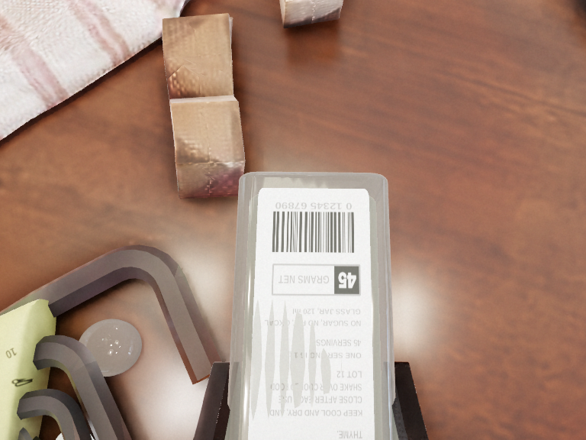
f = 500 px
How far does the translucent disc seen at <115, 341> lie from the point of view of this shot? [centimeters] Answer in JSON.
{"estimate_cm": 15.4}
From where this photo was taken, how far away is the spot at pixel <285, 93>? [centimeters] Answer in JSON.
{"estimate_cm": 18.6}
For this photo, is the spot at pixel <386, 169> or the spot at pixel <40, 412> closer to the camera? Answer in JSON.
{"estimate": "spot at pixel <40, 412>"}
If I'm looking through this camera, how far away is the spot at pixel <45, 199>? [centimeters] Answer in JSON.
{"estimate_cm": 17.7}
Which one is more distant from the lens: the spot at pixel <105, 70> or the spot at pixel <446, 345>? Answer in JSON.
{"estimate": "spot at pixel <105, 70>"}
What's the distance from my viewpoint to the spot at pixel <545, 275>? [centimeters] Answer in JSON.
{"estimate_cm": 16.5}
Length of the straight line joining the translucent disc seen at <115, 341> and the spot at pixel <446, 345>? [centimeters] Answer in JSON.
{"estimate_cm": 10.5}
